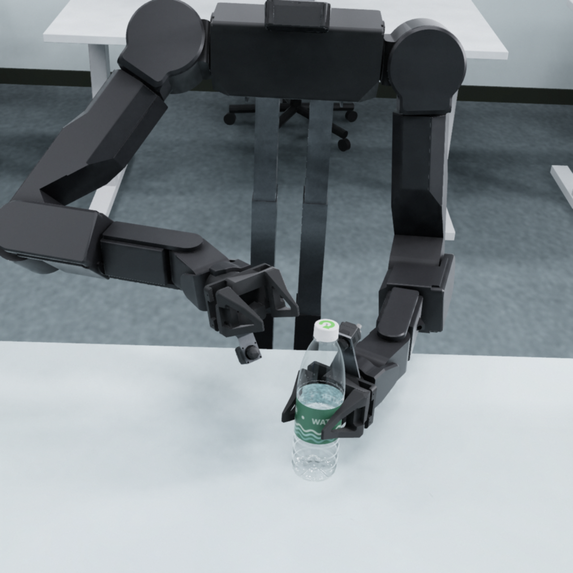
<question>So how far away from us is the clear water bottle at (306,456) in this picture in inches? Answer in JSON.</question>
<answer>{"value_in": 45}</answer>
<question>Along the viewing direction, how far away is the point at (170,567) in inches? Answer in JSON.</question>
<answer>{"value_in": 41}</answer>
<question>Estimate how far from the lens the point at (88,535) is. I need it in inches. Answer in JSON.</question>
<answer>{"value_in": 43}</answer>
